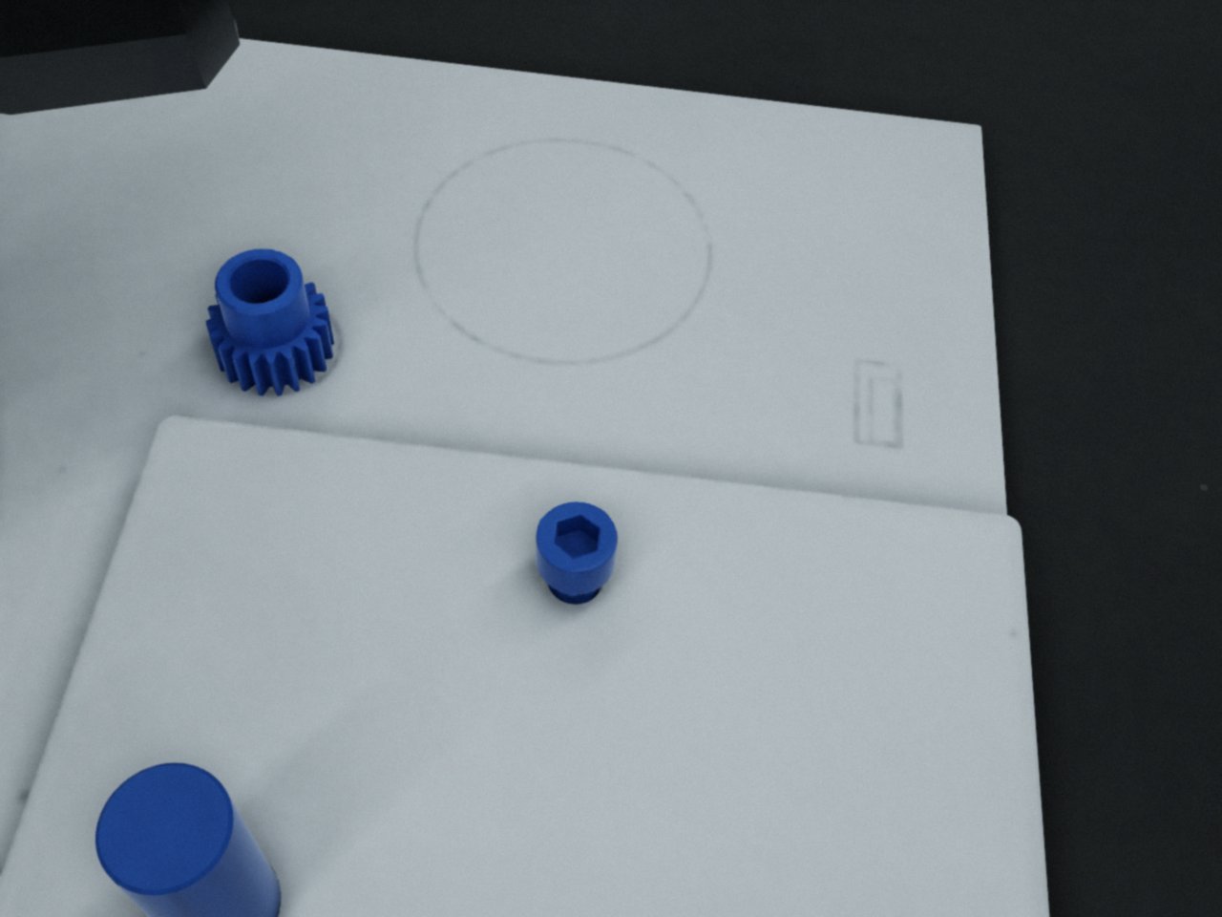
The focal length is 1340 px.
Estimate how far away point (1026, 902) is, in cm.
19.7
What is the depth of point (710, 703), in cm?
21.0
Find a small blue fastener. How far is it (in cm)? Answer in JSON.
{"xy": [569, 539], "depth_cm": 21.3}
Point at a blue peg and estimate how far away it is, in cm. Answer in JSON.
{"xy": [143, 826], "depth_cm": 15.9}
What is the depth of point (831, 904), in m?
0.195
